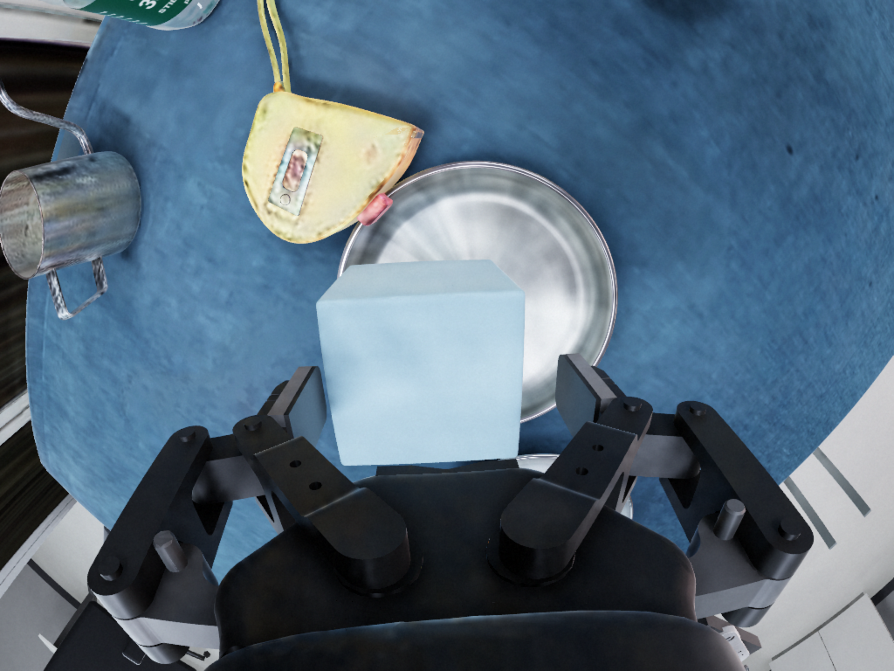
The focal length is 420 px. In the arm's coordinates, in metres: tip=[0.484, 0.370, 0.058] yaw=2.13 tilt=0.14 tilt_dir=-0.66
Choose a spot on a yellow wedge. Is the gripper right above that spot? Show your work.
Yellow wedge: at (313, 170)
Where the gripper would land: (451, 320)
Error right in the picture: about -0.053 m
Error up in the picture: about 0.077 m
Picture right, in the arm's axes = (cos(yaw), sin(yaw)) = (cos(2.13), sin(2.13)) = (-0.531, 0.848)
Picture up, in the arm's axes = (-sin(yaw), cos(yaw)) = (-0.848, -0.531)
Move = error right * picture right + error up * picture up = -0.053 * (-0.531, 0.848) + 0.077 * (-0.848, -0.531) = (-0.037, -0.086) m
Goal = tip + move = (0.484, 0.370) + (-0.037, -0.086) = (0.447, 0.284) m
Distance to move = sqrt((-0.037)^2 + (-0.086)^2) = 0.094 m
Lined up (within 0.02 m)? 0.094 >= 0.02, so no
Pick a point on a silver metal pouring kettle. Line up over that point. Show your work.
Silver metal pouring kettle: at (86, 219)
Where the gripper would land: (451, 320)
Error right in the picture: about -0.193 m
Error up in the picture: about 0.076 m
Picture right, in the arm's axes = (cos(yaw), sin(yaw)) = (cos(2.13), sin(2.13)) = (-0.531, 0.848)
Picture up, in the arm's axes = (-sin(yaw), cos(yaw)) = (-0.848, -0.531)
Move = error right * picture right + error up * picture up = -0.193 * (-0.531, 0.848) + 0.076 * (-0.848, -0.531) = (0.038, -0.204) m
Goal = tip + move = (0.484, 0.370) + (0.038, -0.204) = (0.522, 0.166) m
Distance to move = sqrt(0.038^2 + (-0.204)^2) = 0.208 m
Lined up already (within 0.02 m)? 0.208 >= 0.02, so no
